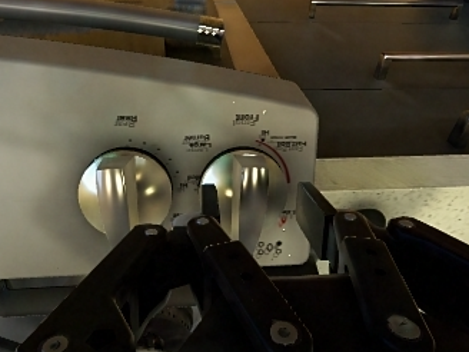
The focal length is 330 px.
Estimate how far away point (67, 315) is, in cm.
7.7
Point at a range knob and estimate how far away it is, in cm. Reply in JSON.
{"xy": [146, 188], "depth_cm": 18.0}
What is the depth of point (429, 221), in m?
0.255
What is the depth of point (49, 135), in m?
0.187
